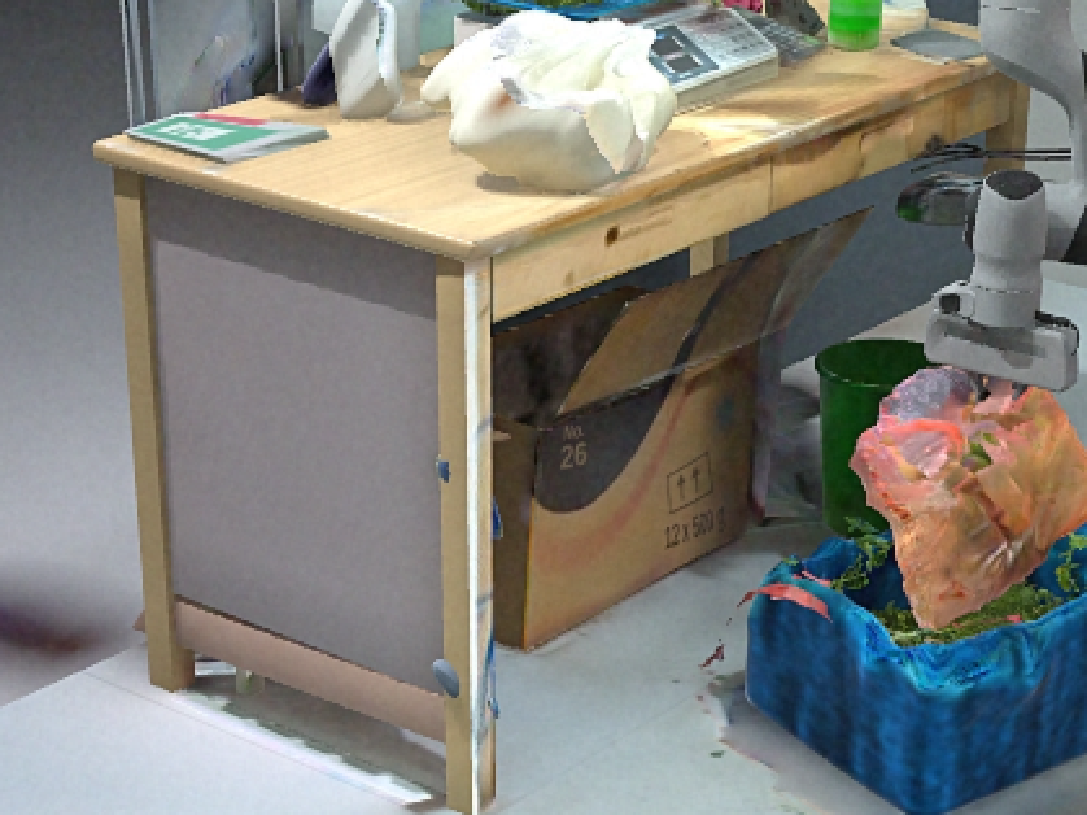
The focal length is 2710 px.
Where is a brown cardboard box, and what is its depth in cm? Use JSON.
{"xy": [623, 432], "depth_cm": 375.9}
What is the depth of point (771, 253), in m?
3.674
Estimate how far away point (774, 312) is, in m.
3.899
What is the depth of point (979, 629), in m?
3.526
